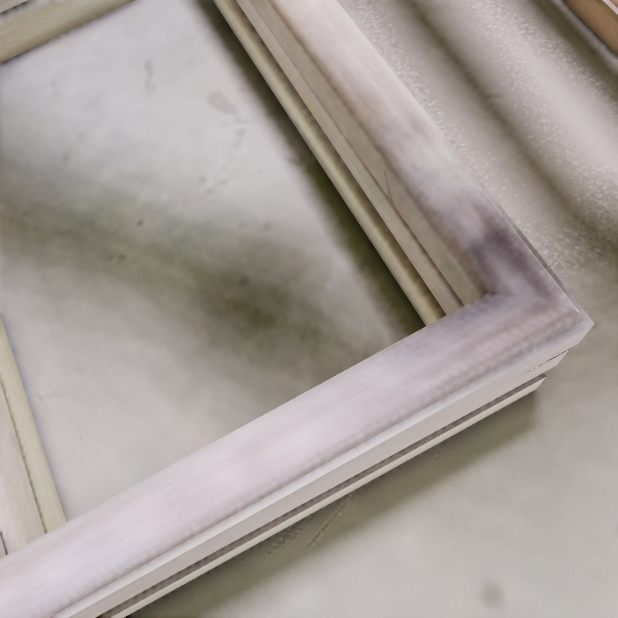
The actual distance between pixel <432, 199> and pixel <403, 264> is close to 9 centimeters.
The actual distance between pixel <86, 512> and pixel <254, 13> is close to 34 centimeters.
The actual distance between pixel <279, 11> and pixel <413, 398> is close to 24 centimeters.
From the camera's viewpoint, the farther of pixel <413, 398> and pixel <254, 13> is pixel <254, 13>.
